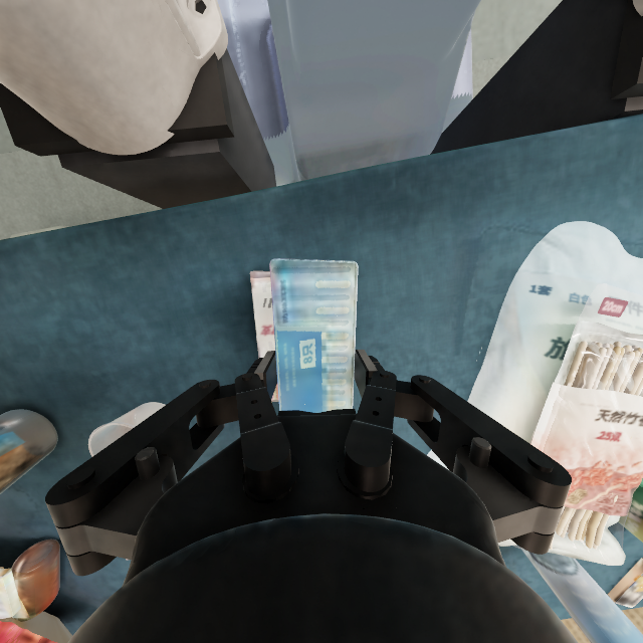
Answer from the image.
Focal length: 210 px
The camera sees the spot at pixel (97, 462) at a depth of 0.060 m.
Along the camera's viewing axis, the spot at pixel (462, 213) is 0.200 m out.
The z-distance from the camera to the spot at pixel (606, 444) is 0.197 m.
Measured point to point, the spot at pixel (620, 146) and the spot at pixel (20, 348) are 0.616 m apart.
